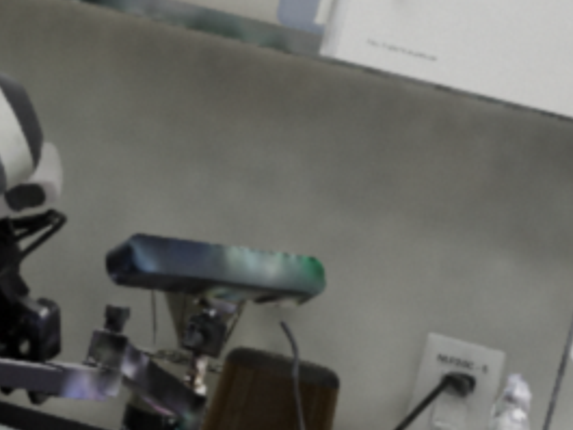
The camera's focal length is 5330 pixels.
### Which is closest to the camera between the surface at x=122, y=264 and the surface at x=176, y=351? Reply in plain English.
Pretty sure it's the surface at x=122, y=264.

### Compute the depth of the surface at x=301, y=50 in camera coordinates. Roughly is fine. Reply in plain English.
4.3 m, roughly.

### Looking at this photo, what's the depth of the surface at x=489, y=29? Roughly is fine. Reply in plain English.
Roughly 4.0 m from the viewpoint.

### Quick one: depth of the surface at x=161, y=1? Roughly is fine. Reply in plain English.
Looks like 4.3 m.

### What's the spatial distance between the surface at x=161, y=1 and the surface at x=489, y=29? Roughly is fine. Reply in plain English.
It comes to 0.4 m.

